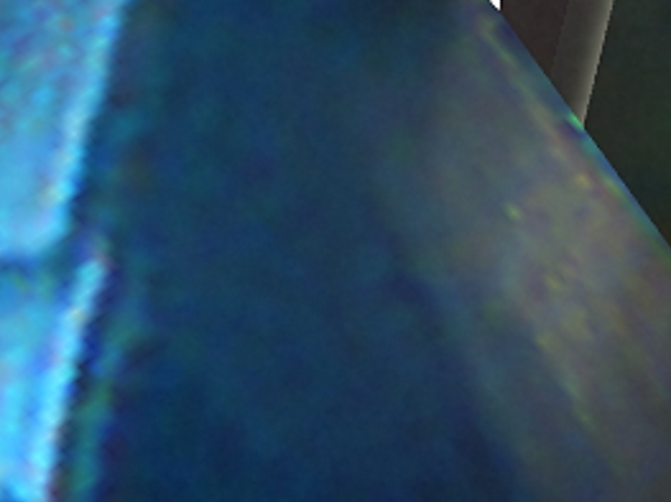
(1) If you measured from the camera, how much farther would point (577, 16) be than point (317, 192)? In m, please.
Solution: 0.114
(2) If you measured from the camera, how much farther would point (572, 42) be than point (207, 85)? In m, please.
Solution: 0.109
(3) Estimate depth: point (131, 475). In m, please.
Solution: 0.313
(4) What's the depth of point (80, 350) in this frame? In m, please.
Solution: 0.318
